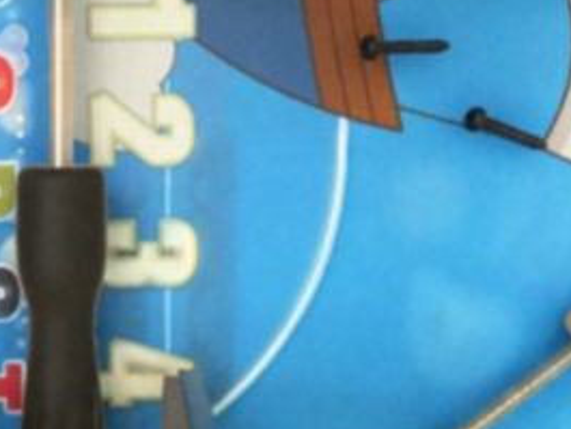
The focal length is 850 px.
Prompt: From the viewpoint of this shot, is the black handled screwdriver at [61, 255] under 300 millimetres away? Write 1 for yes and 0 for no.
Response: 1

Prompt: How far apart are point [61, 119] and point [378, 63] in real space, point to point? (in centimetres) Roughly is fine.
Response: 7 centimetres

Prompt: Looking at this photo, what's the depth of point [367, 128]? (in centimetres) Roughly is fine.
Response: 19 centimetres

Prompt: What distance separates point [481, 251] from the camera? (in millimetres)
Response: 200 millimetres

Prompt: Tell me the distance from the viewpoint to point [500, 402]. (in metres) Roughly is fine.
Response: 0.20 metres

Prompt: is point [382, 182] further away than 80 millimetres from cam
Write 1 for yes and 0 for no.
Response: 1

